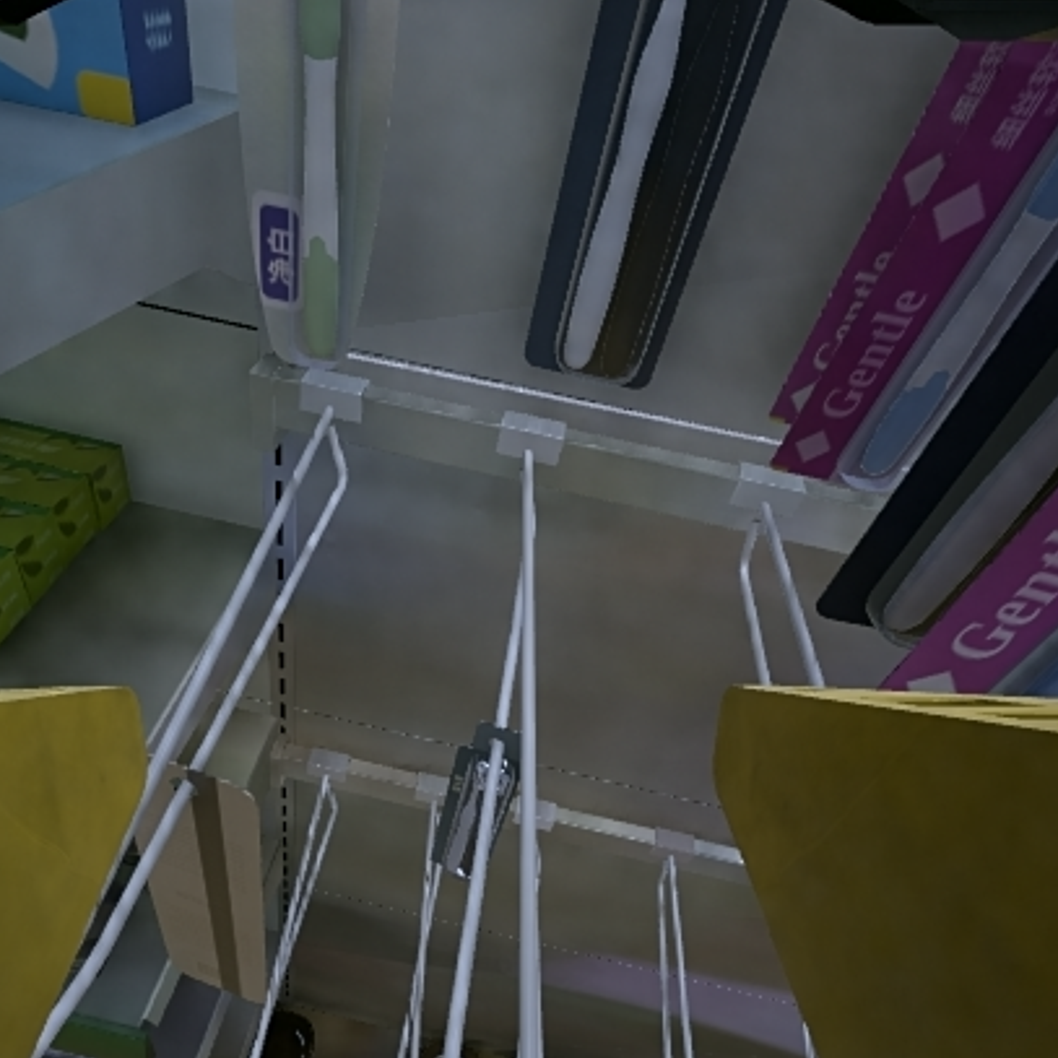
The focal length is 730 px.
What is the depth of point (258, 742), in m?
0.573
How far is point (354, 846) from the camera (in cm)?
71.3
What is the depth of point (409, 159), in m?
0.313
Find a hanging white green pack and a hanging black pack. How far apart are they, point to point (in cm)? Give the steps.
Hanging white green pack: pixel (323, 206), depth: about 23.4 cm
Hanging black pack: pixel (687, 107), depth: about 23.7 cm
Difference in the image plane: about 12.2 cm
Depth difference = 23.7 - 23.4 = 0.3 cm
Total distance = sqrt(difference in the image plane^2 + depth difference^2) = sqrt(12.2^2 + 0.3^2) = 12.2 cm
